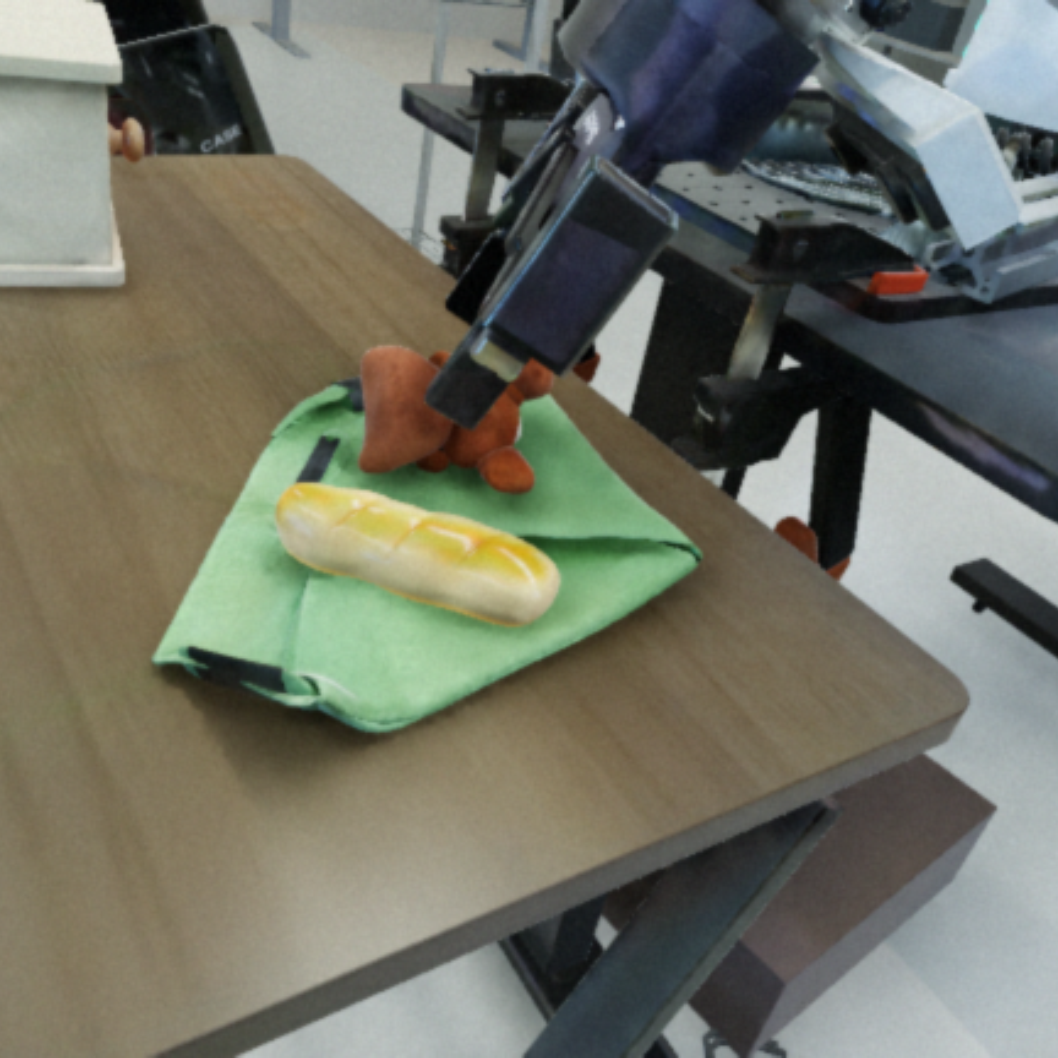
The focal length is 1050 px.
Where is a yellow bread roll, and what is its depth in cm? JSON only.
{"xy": [412, 549], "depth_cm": 34.5}
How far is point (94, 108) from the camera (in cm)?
49.9
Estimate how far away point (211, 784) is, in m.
0.289
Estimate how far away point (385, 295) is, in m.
0.593
